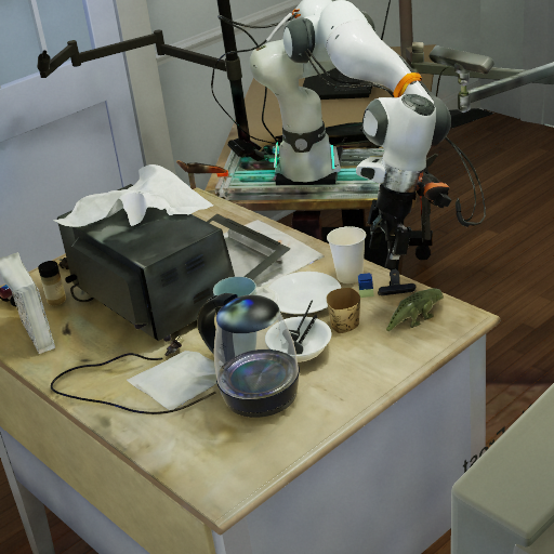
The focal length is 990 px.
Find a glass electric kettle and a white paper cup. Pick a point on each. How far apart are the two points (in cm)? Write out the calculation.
Glass electric kettle: pixel (243, 348), depth ≈ 184.4 cm
White paper cup: pixel (343, 243), depth ≈ 231.0 cm
Gap across the image ≈ 30.2 cm
Depth gap = 231.0 − 184.4 = 46.6 cm
Distance = √(gap across the image² + depth gap²) = √(30.2² + 46.6²) = 55.5 cm
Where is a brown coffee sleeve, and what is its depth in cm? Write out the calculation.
Position in the image: (342, 299)
Opposite edges: (328, 310), (360, 310)
Apparent size = 360 − 328 = 32 px
Actual size ≈ 6.9 cm
Depth = focal length × actual size / apparent size = 990 × 6.9 / 32 = 213.5 cm
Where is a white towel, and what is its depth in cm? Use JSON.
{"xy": [162, 196], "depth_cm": 223.8}
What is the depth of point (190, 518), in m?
1.77
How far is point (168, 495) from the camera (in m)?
1.80
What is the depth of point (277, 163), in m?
2.95
